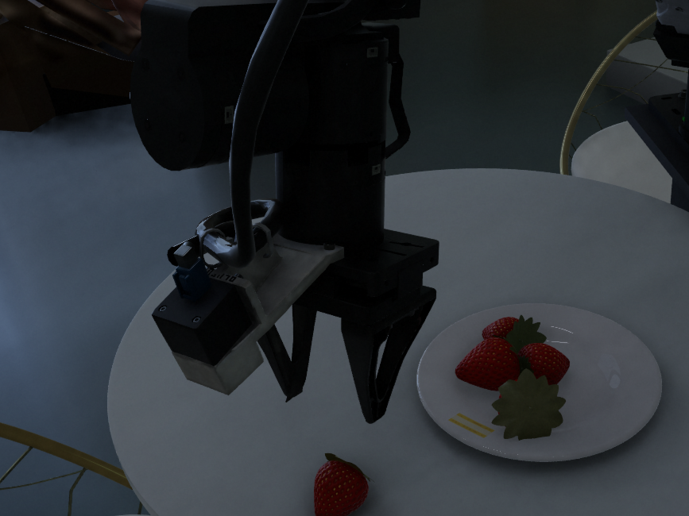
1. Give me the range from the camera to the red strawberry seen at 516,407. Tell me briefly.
Estimated at 526 millimeters.
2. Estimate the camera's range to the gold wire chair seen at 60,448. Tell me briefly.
804 millimeters, roughly.
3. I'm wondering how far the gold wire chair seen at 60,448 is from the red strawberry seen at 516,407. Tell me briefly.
I'd say 471 millimeters.
